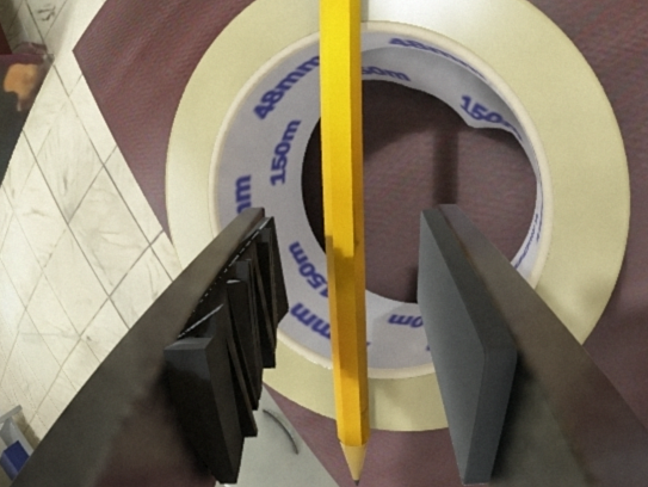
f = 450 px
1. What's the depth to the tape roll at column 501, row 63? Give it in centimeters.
about 8 centimeters
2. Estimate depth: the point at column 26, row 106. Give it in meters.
about 1.34 meters
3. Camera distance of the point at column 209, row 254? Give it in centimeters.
about 6 centimeters
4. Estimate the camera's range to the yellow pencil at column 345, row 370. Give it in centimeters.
about 10 centimeters
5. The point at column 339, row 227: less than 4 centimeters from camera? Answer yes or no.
no
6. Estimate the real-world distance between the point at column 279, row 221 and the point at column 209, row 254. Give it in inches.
about 3 inches
